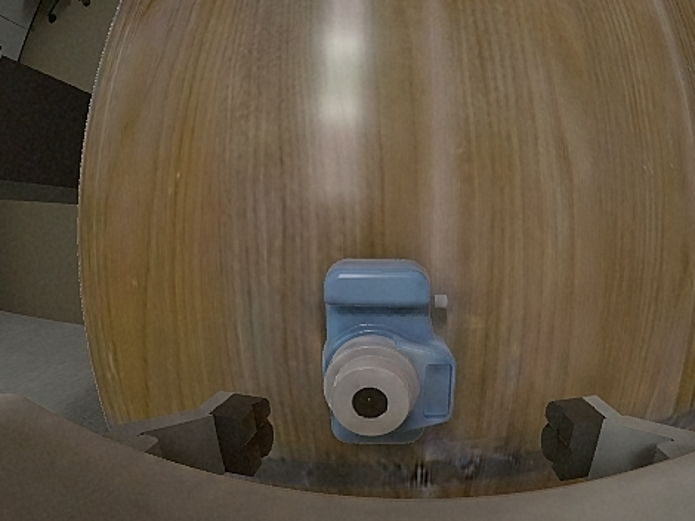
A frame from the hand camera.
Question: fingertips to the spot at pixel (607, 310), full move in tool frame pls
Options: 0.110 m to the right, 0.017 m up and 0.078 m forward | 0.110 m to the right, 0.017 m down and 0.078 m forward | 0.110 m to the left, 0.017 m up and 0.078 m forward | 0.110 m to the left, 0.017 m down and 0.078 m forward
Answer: 0.110 m to the right, 0.017 m up and 0.078 m forward

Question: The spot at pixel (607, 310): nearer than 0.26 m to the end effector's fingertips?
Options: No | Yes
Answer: Yes

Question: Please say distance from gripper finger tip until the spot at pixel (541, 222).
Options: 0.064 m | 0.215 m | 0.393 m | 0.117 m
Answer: 0.117 m

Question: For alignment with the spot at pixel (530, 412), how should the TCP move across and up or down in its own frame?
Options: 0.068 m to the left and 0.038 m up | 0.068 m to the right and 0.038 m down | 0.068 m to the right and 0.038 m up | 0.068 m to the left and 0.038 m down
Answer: 0.068 m to the right and 0.038 m down

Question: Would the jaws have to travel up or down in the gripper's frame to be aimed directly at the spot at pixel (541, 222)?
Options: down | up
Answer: up

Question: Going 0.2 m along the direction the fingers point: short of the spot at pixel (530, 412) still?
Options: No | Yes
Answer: No

